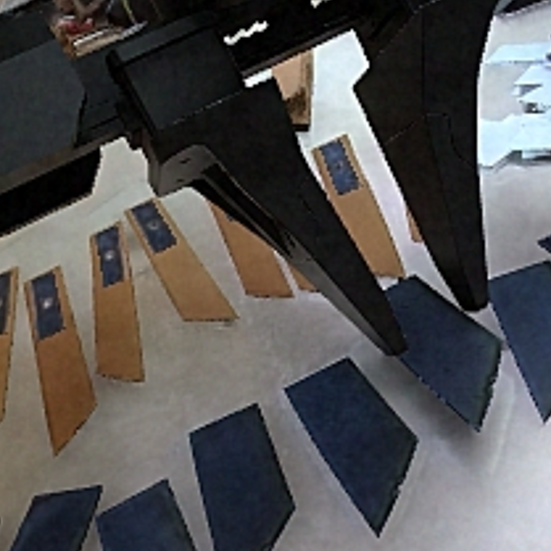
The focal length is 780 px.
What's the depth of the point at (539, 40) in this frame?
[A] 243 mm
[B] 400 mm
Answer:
B
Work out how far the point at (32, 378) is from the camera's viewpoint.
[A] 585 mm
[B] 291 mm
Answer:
B
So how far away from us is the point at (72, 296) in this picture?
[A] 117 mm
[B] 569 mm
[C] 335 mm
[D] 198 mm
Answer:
C
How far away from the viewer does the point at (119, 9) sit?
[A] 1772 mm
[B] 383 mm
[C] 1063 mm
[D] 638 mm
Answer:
D
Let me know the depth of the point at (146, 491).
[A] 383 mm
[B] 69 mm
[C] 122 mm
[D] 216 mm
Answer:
D
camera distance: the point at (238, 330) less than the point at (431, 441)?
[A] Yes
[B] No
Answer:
B
